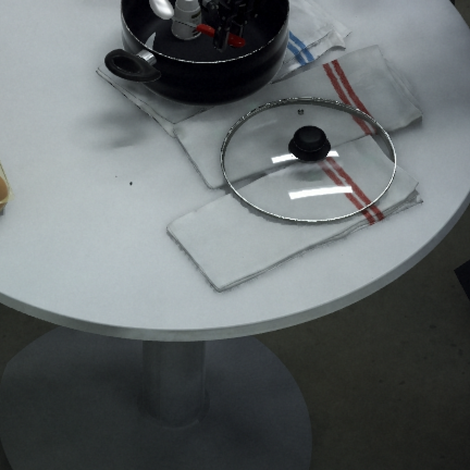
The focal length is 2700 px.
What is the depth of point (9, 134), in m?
3.838
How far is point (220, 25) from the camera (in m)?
3.766
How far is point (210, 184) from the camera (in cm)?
375.2
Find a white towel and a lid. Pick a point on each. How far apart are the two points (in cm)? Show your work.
White towel: at (255, 248), depth ≈ 366.5 cm
Lid: at (274, 172), depth ≈ 372.6 cm
Gap in the image plane ≈ 10.9 cm
Depth gap = 372.6 − 366.5 = 6.1 cm
Total distance = √(gap in the image plane² + depth gap²) = √(10.9² + 6.1²) = 12.5 cm
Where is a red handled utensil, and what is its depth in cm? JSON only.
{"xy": [165, 5], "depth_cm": 390.3}
